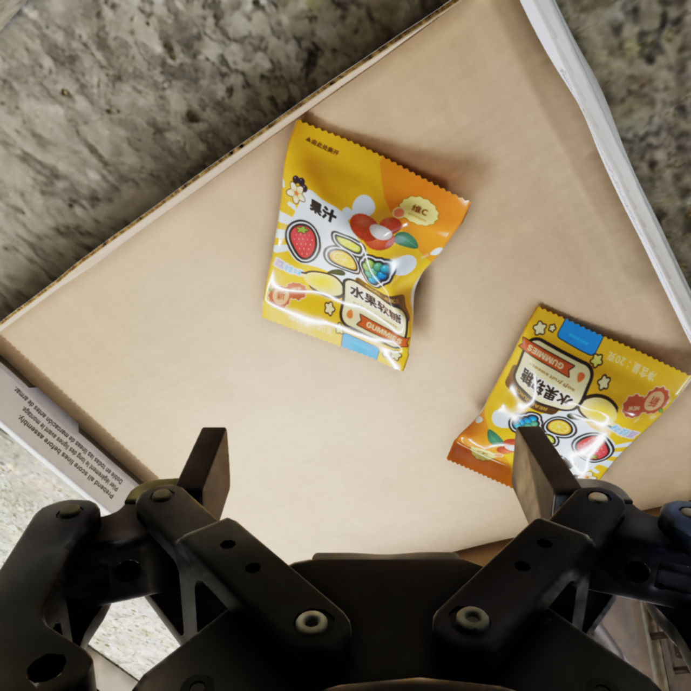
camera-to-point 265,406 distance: 405 mm
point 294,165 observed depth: 287 mm
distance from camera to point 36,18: 284 mm
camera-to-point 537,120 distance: 262 mm
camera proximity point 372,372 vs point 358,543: point 372,372
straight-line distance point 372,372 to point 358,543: 174 mm
